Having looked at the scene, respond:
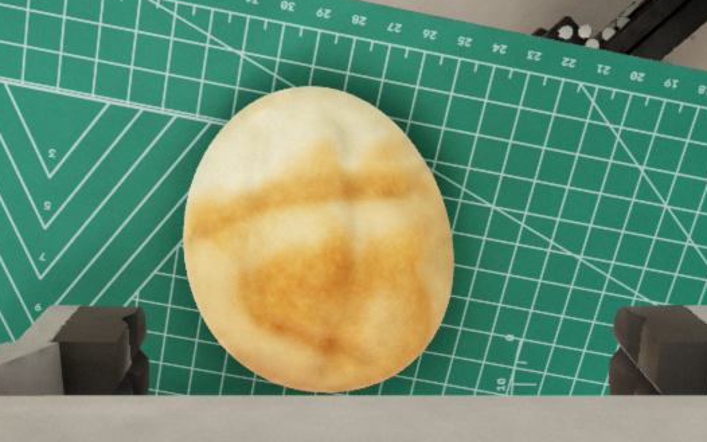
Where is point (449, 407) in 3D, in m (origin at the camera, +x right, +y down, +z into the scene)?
(0.009, 0.018, 0.074)

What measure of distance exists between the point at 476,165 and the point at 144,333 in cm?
12.8

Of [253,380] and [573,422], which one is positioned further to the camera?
[253,380]

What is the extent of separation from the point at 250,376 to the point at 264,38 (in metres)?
0.105

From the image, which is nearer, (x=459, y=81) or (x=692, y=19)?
(x=459, y=81)

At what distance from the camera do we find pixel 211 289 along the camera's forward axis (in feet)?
0.649

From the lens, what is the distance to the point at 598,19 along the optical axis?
0.973 m

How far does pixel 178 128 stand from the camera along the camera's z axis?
22.2cm

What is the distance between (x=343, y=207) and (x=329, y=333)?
33 millimetres

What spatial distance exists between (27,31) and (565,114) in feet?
0.502

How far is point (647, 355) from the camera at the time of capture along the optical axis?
117mm

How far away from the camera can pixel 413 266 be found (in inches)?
7.56

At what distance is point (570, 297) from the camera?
0.241 meters

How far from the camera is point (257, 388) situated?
0.810ft

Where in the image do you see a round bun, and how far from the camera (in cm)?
(286, 265), 18.6 cm

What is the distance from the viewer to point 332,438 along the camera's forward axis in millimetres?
68

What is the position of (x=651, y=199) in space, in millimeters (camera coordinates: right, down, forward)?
(88, -6, 232)

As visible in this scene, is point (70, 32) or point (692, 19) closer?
point (70, 32)
